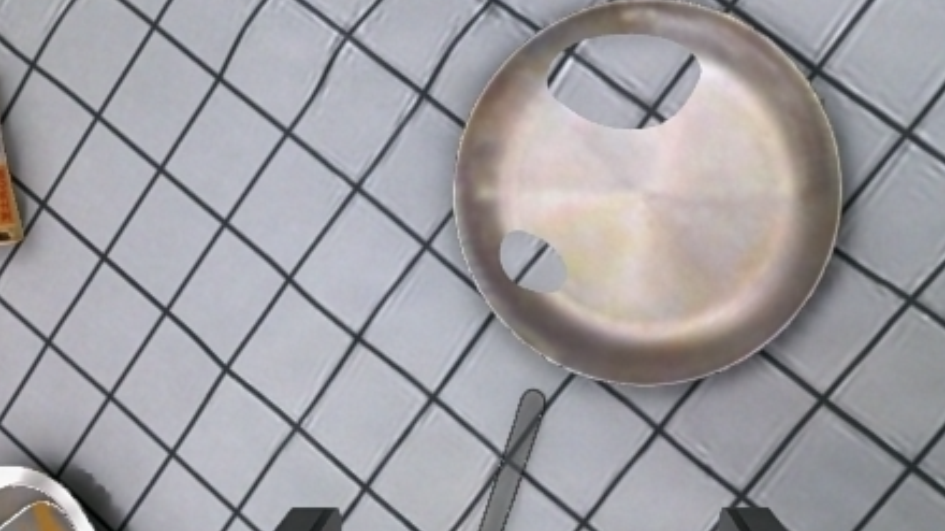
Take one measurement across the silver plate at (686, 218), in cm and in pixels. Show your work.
Actual size ≈ 14.0 cm
Opposite edges: (453, 192), (841, 192)
Apparent size = 841 − 453 = 388 px
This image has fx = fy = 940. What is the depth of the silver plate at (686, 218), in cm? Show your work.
Depth = focal length × actual size / apparent size = 940 × 14.0 / 388 = 33.9 cm
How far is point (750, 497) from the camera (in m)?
0.345
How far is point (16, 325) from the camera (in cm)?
41.7
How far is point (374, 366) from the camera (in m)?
0.378
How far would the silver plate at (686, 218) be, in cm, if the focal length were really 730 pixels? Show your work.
Depth = focal length × actual size / apparent size = 730 × 14.0 / 388 = 26.3 cm
